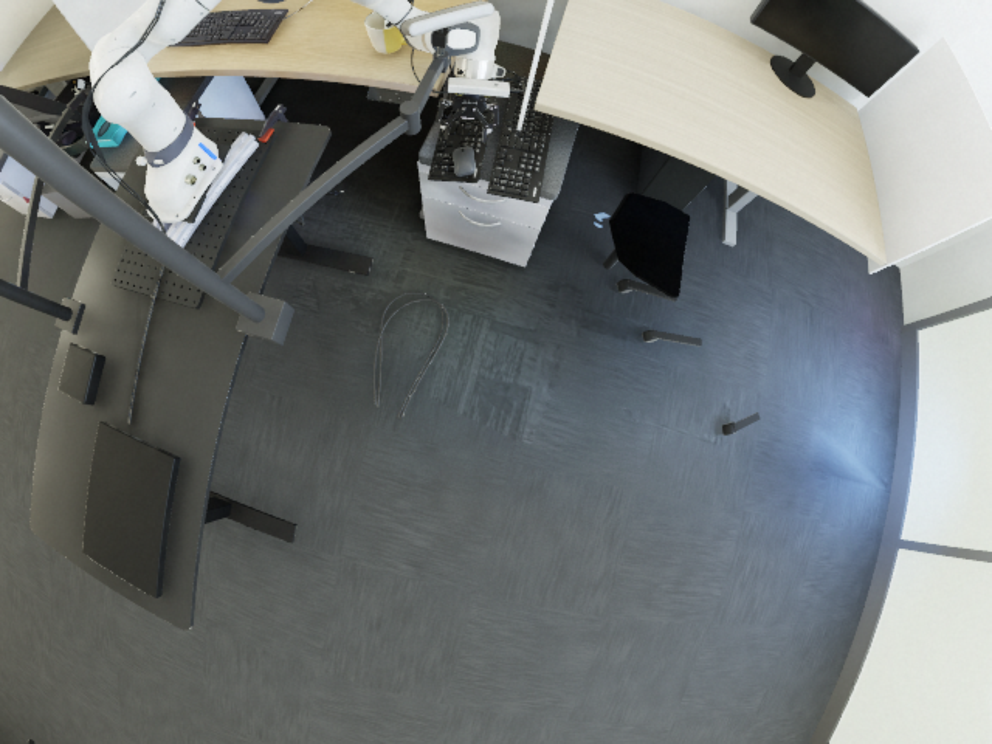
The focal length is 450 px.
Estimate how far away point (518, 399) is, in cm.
156.2
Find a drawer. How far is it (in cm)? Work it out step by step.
Location: (513, 242)
Opposite edges: (424, 216), (532, 248)
Size in pixels = sqrt((532 - 424)^2 + (248 - 216)^2) = 113 px
Physical size: about 38.3 cm
Depth = focal length * physical size / size in pixels = 450 * 38.3 / 113 = 152.5 cm
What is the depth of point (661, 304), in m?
1.67
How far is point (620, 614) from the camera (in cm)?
147.4
